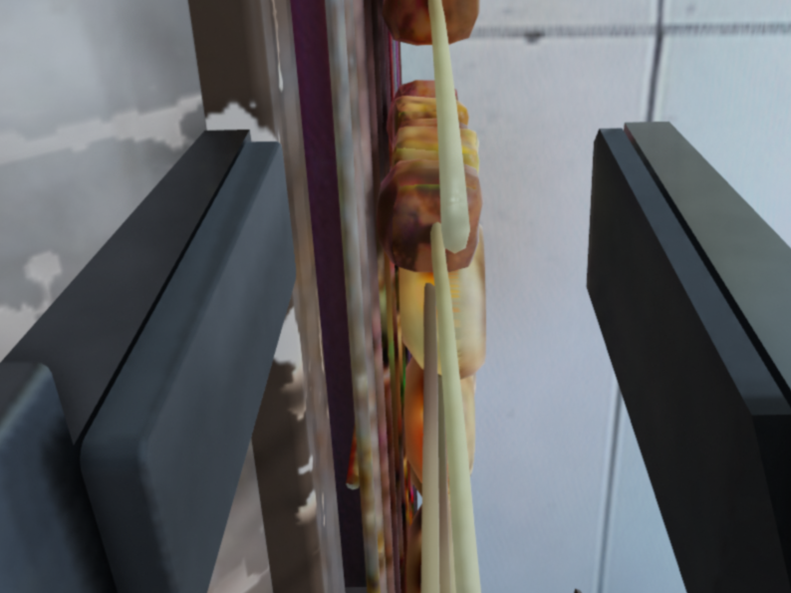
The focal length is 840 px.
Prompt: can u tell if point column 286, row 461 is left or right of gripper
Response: left

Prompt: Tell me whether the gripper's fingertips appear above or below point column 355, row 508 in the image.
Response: above

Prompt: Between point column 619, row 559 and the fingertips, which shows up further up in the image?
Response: the fingertips

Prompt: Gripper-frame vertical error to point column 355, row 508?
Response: 288 mm down

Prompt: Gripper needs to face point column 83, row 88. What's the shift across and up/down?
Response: 45 mm left; 2 mm up

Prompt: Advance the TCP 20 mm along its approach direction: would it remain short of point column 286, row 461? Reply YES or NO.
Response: YES

